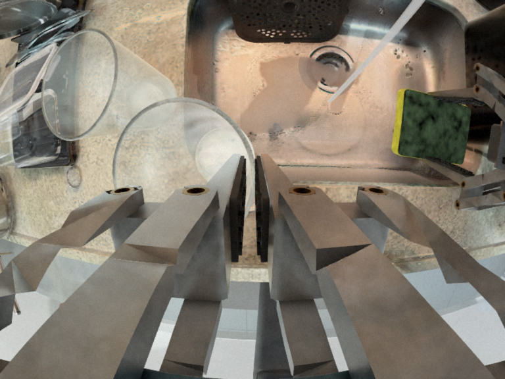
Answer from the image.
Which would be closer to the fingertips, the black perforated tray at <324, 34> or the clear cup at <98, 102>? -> the clear cup
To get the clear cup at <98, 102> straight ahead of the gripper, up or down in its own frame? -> up
